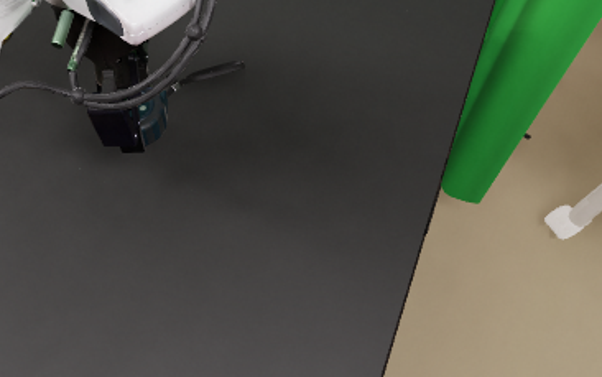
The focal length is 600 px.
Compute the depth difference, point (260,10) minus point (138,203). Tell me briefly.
Depth-wise, point (260,10) exceeds point (138,203) by 144 millimeters.
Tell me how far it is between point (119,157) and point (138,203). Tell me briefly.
The segment joining point (119,157) and point (138,203) has a length of 59 millimeters.
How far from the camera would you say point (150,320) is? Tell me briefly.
Seen from the camera, point (150,320) lies at a depth of 510 millimeters.
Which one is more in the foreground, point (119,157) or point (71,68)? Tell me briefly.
Of point (119,157) and point (71,68), nearest the camera position is point (71,68).
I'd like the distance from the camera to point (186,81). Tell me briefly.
Point (186,81) has a depth from the camera of 574 millimeters.
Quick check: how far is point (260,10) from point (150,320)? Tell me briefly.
Between point (260,10) and point (150,320), the distance is 389 millimeters.
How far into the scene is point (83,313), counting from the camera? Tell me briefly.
The estimated depth of point (83,313) from the camera is 506 millimeters.
